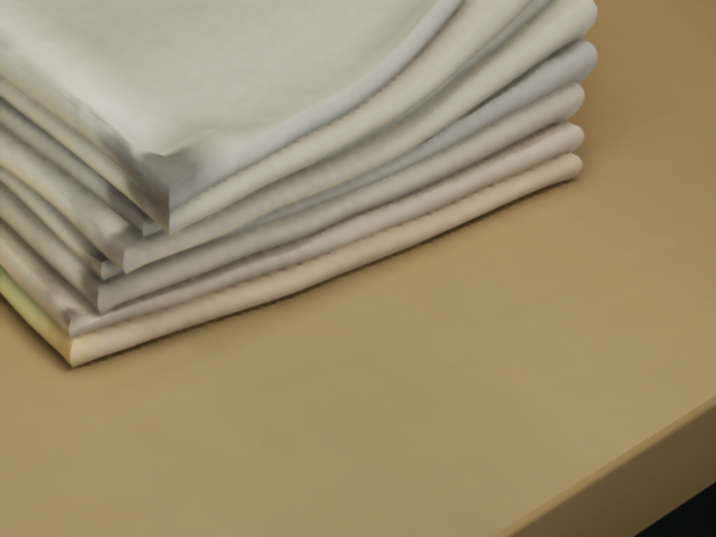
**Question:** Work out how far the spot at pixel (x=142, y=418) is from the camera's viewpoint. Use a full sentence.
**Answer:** The spot at pixel (x=142, y=418) has a depth from the camera of 576 mm.

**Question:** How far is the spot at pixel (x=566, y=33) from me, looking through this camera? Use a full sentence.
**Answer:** The image puts the spot at pixel (x=566, y=33) at a depth of 646 mm.

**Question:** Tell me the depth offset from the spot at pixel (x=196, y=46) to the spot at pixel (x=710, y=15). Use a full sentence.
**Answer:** Depth-wise, the spot at pixel (x=710, y=15) exceeds the spot at pixel (x=196, y=46) by 143 mm.

